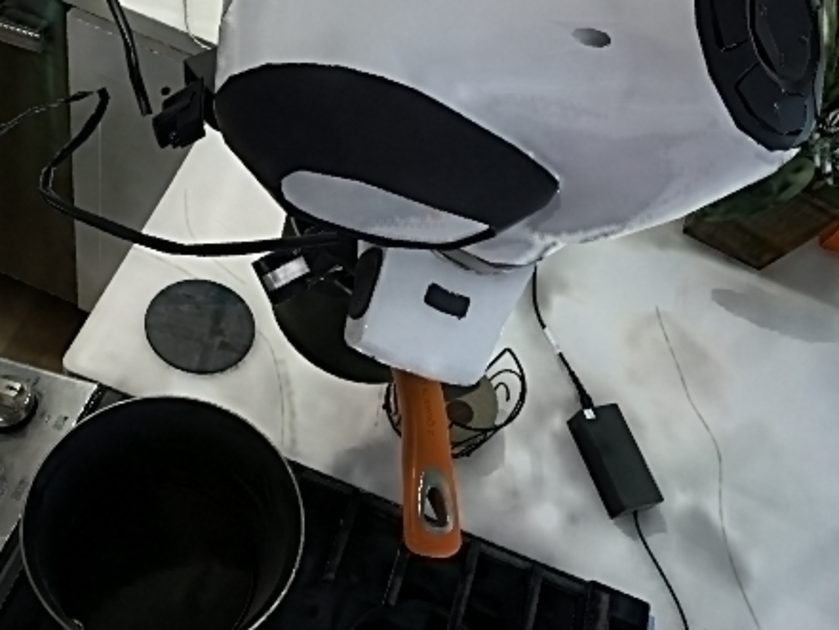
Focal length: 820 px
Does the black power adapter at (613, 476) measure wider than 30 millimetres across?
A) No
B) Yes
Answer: B)
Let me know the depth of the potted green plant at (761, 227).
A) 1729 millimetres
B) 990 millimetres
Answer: B)
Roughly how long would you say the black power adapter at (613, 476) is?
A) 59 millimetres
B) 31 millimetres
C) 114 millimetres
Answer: C)
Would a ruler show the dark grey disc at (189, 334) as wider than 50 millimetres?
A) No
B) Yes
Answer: B)
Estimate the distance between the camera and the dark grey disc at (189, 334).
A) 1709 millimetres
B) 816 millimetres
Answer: B)
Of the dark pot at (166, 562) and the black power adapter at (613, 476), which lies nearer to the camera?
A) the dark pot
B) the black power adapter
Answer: A)
